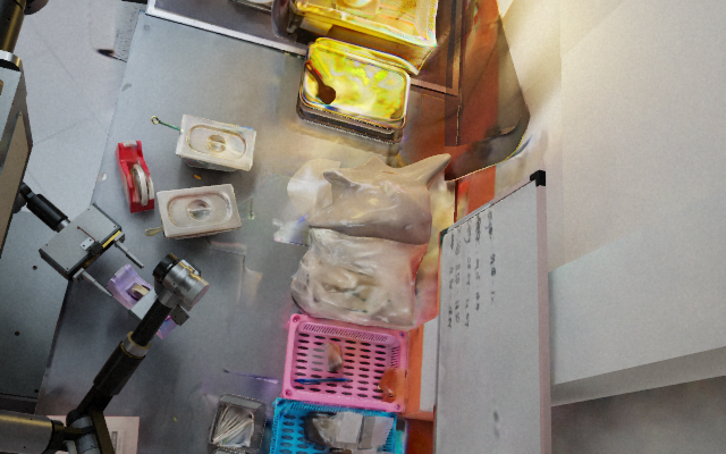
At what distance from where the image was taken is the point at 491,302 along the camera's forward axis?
4.746ft

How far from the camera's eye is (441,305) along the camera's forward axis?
5.440 feet

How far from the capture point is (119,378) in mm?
1332

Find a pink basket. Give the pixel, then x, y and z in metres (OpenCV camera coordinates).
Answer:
(387, 405), at (0.058, 0.426, 1.749)

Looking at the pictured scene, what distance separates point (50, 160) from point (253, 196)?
105.0cm

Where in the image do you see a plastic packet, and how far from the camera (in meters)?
(364, 443), 1.710 meters

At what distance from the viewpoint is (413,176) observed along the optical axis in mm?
1868

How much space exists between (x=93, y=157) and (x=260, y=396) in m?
1.30

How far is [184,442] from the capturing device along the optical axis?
1.63 metres

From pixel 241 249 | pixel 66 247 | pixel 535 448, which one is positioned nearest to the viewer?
pixel 535 448

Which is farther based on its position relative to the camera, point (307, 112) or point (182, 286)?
point (307, 112)

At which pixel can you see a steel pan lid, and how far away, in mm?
[193,208], 1709 mm

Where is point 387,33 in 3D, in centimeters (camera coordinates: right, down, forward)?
(6.7, -53.2, 201.6)

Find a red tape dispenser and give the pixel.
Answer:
(142,198)

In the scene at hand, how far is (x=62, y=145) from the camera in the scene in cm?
256.7

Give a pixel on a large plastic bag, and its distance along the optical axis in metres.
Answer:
(379, 272), 1.753 metres

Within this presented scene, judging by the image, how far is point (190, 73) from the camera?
1.93 meters

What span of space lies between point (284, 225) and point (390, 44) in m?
0.60

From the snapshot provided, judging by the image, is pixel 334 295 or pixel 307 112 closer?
pixel 334 295

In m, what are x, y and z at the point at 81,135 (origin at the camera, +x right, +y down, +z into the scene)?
(-1.000, -0.324, 2.601)

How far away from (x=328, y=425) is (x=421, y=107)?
95.3 centimetres

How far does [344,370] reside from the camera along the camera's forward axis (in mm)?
1795
